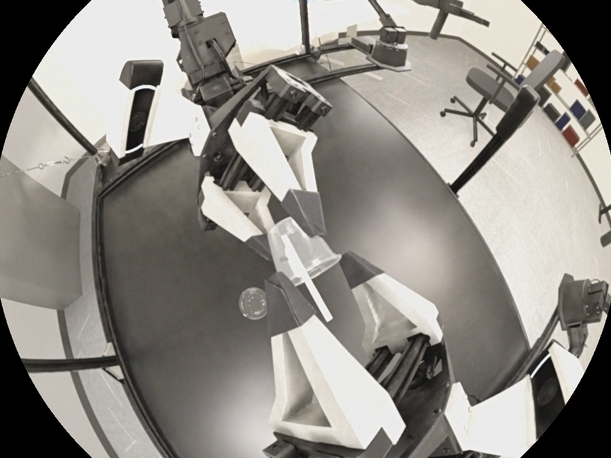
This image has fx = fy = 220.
- Out of the cup lid at column 256, row 308 and the clear plastic cup at column 286, row 244, which one is the farther away? Reply in plain English.
- Between the cup lid at column 256, row 308 and the clear plastic cup at column 286, row 244, the object deeper in the scene is the cup lid.
- Quick one: the spot at pixel column 307, row 146 or the spot at pixel column 237, row 286, which is farther out from the camera? Reply in plain English.
- Given the spot at pixel column 237, row 286 and the spot at pixel column 307, row 146, the farther one from the lens is the spot at pixel column 237, row 286.
- So how far away from us is the spot at pixel column 182, row 60 in this picture? Reply in plain English.
- From where the picture was taken, the spot at pixel column 182, row 60 is about 15.6 cm away.
- Now find how far the cup lid at column 256, row 308 is from the spot at pixel column 355, row 123. Reply in plain English.
- In the real scene, the spot at pixel column 355, row 123 and the cup lid at column 256, row 308 are separated by 40.7 cm, point to point.
- For this image, is the spot at pixel column 242, row 196 less than 8 cm away from the camera?
- No.
- I want to know how far the spot at pixel column 106, row 204 is from the camera. Reply in plain English.
- The spot at pixel column 106, row 204 sits 39.1 cm from the camera.
